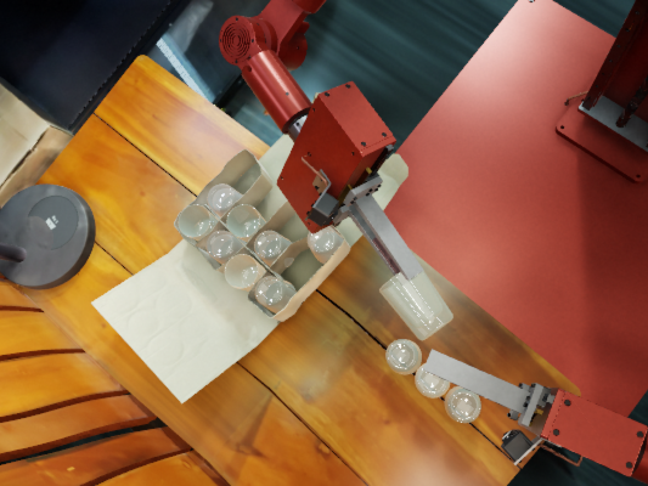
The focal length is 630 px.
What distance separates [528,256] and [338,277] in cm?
34.4

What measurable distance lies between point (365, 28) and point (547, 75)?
0.529 meters

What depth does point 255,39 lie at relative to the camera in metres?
0.657

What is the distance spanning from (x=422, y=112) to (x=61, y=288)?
2.762ft

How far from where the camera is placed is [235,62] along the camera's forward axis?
0.676 meters

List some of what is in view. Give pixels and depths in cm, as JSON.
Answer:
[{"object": "dark grey stand", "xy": [46, 232], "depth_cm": 99.7}, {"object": "clear cup", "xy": [403, 355], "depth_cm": 81.7}]

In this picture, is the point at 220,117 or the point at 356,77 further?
the point at 356,77

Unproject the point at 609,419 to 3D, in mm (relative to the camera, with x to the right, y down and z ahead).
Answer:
(229, 142, 494)

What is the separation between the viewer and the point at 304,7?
653mm

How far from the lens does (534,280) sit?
3.378ft

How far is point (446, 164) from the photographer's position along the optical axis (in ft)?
3.603

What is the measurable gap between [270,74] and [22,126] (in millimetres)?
570

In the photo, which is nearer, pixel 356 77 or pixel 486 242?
pixel 486 242

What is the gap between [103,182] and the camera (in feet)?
3.356

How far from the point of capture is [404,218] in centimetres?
109.2

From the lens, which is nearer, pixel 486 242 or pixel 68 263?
pixel 68 263

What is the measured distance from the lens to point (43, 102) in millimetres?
1092

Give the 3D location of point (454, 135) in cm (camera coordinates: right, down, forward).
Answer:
(23.2, -19.2, 110.7)
